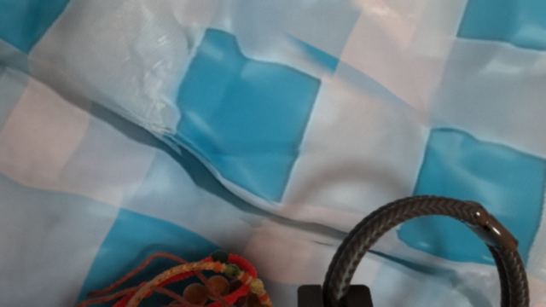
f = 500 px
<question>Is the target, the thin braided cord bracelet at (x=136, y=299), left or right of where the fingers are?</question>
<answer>For the thin braided cord bracelet at (x=136, y=299), it's left.</answer>
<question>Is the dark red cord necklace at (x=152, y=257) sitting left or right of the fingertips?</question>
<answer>The dark red cord necklace at (x=152, y=257)? left.</answer>
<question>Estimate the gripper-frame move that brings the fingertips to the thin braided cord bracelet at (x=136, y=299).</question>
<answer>Measured from the fingertips in gripper coordinates, the thin braided cord bracelet at (x=136, y=299) lies 0.073 m left, 0.018 m down and 0.021 m forward.</answer>
